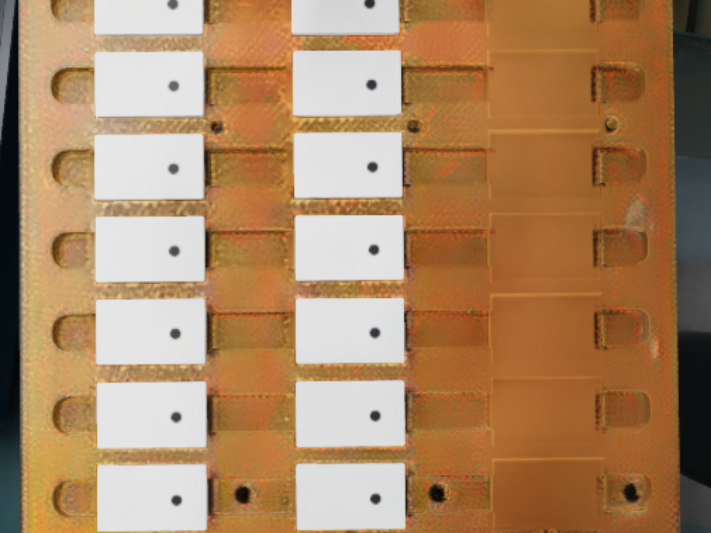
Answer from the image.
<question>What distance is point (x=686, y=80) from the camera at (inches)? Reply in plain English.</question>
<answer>Estimated at 30.3 inches.</answer>
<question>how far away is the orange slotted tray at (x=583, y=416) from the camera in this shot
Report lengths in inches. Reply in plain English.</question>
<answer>About 8.9 inches from the camera.</answer>
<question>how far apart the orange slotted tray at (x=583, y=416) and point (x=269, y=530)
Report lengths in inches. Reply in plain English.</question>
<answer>They're about 4.3 inches apart.</answer>
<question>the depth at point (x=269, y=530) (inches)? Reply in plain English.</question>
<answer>Close to 8.8 inches.</answer>
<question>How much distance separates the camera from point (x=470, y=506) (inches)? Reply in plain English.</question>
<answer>Roughly 9.0 inches from the viewpoint.</answer>
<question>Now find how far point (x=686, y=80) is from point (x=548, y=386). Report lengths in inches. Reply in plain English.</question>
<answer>Looks like 26.0 inches.</answer>
